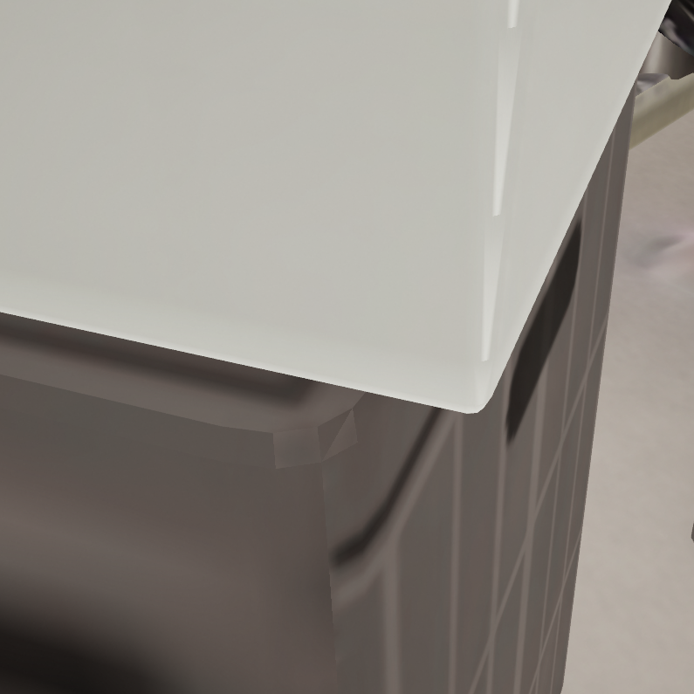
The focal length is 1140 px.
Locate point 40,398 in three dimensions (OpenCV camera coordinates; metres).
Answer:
(-0.051, 0.009, 0.193)

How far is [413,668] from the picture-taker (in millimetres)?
253

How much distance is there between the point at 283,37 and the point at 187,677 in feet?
0.429

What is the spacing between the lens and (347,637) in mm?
210

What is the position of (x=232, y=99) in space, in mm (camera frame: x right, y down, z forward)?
(-16, -34, 158)

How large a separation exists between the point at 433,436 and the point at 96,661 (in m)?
0.082

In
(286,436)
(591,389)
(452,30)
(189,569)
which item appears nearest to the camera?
(452,30)

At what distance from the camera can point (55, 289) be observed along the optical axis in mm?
197

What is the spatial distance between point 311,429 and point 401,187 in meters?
0.045

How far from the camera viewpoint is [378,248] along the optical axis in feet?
0.542

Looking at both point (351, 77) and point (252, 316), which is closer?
point (351, 77)

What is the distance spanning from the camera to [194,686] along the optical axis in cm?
22.5

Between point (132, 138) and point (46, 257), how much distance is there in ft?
0.111

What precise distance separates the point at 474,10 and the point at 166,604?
0.125 m

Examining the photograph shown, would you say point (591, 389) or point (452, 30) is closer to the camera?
point (452, 30)

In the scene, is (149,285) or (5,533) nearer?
(149,285)

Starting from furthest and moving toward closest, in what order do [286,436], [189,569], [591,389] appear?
[591,389], [189,569], [286,436]

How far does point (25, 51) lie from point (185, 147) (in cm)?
2.7

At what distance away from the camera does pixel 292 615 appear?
0.661 feet

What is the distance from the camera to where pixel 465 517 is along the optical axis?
276mm

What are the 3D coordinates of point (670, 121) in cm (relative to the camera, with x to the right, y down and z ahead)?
(23.5, -16.3, 82.5)

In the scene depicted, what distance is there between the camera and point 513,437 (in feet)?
1.047

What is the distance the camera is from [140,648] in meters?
0.224
